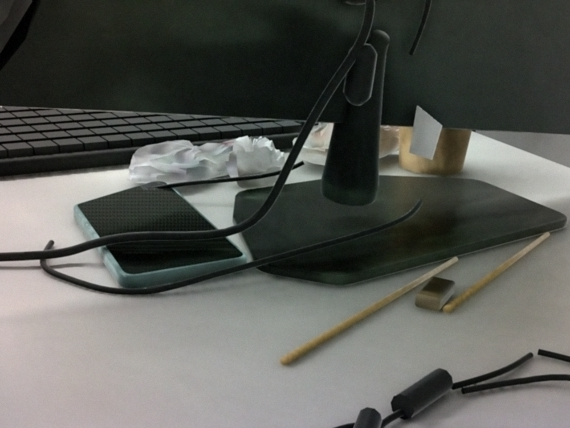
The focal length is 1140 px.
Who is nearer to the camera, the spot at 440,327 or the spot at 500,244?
the spot at 440,327
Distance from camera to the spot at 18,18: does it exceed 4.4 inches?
yes
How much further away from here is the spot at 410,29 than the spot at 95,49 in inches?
4.6 inches
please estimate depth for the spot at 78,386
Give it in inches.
20.2 inches
